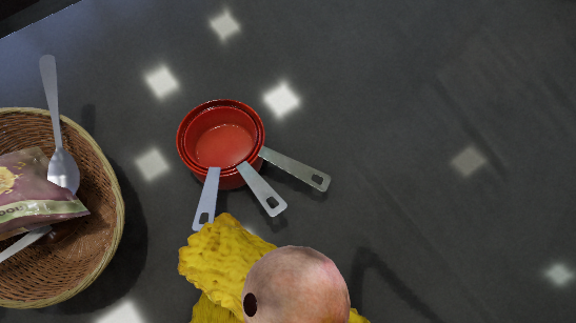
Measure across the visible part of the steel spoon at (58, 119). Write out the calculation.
Physical size ~ 13.1 cm
Edge pixels: (54, 57), (64, 187)
Size in the image = sqrt((64 - 54)**2 + (187 - 57)**2) = 130 px
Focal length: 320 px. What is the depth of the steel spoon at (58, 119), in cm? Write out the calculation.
Depth = focal length * physical size / size in the image = 320 * 13.1 / 130 = 32.2 cm
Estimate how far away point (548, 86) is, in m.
0.396
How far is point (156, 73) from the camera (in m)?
0.429
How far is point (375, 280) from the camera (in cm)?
32.9
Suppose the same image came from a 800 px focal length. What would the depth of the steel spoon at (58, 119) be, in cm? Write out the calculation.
Depth = focal length * physical size / size in the image = 800 * 13.1 / 130 = 80.6 cm
